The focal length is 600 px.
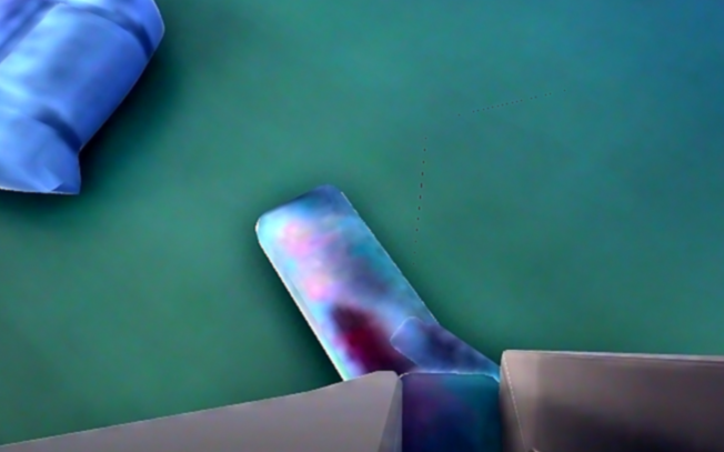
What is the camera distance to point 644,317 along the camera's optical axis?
9.8cm

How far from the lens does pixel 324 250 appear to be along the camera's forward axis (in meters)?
0.089

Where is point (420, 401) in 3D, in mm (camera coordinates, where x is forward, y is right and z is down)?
(75, 7, 22)

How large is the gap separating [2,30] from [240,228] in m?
0.056

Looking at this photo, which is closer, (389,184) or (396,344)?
(396,344)

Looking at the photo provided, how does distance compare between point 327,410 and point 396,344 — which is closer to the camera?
point 327,410

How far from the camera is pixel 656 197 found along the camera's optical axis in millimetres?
110

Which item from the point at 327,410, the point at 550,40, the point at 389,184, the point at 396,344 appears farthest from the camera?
the point at 550,40

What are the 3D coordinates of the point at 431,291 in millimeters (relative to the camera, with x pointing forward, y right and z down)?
(100, 12, 11)

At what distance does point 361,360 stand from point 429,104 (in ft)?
0.202

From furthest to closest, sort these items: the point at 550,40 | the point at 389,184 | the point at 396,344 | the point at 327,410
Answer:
the point at 550,40
the point at 389,184
the point at 396,344
the point at 327,410

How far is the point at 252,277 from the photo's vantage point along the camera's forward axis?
0.102 metres

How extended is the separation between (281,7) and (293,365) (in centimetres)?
8.4

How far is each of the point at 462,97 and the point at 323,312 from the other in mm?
61

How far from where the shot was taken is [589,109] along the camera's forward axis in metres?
0.122

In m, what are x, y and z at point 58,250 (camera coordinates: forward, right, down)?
(0.105, -0.052, 0.004)

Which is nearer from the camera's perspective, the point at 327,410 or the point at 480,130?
the point at 327,410

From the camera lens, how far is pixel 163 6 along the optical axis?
139 mm

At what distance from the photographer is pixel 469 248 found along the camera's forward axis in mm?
105

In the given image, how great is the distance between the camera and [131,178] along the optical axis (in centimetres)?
11.3

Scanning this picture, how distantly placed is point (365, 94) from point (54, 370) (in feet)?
0.247

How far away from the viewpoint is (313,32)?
0.439 feet

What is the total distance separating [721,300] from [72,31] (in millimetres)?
123
